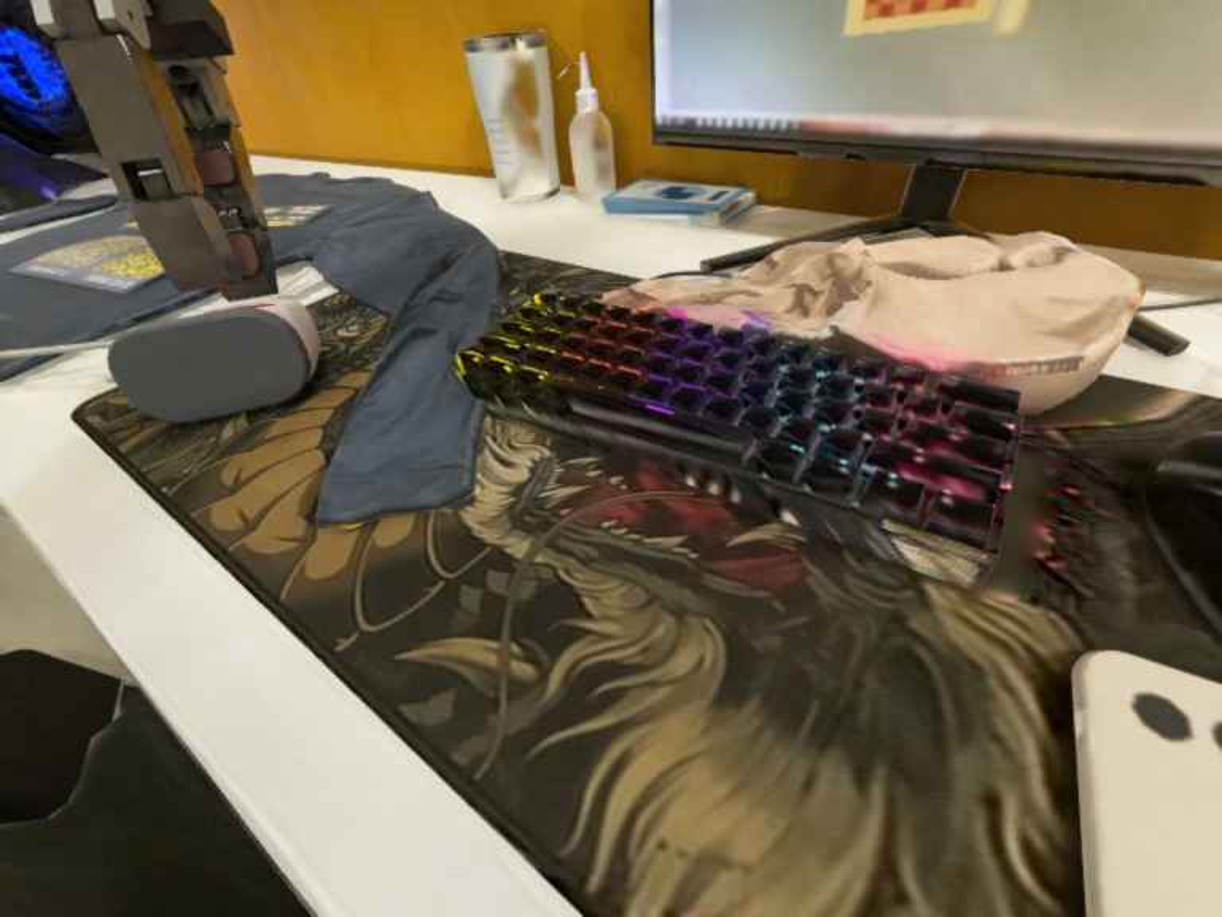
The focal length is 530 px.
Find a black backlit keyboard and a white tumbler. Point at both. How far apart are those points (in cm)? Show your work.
Black backlit keyboard: pixel (825, 472), depth ≈ 21.8 cm
White tumbler: pixel (503, 83), depth ≈ 58.2 cm
Offset across the image ≈ 46.4 cm
Depth offset = 58.2 - 21.8 = 36.4 cm
Total distance = sqrt(offset across the image^2 + depth offset^2) = sqrt(46.4^2 + 36.4^2) = 59.0 cm
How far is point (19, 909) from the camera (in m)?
0.175
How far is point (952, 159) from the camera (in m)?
0.367
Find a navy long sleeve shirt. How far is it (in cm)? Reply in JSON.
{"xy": [363, 239], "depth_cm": 58.1}
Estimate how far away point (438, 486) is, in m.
0.268
